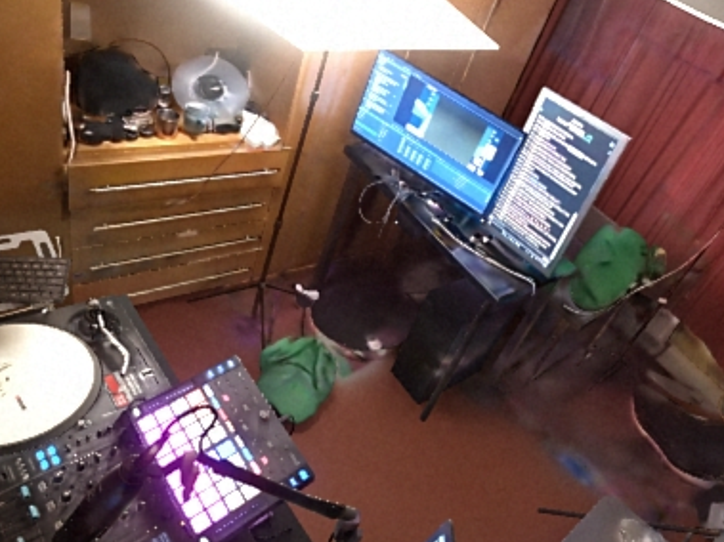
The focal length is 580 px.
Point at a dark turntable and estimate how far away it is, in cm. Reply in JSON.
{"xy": [106, 340], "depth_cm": 136.0}
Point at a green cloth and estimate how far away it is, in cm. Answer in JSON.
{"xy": [293, 367], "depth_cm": 247.6}
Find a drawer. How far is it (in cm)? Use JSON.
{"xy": [113, 226], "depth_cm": 218.0}
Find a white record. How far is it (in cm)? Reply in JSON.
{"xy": [46, 375], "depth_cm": 123.0}
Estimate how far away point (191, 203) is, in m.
2.368
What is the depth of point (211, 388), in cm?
123.6
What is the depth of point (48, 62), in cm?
170.9
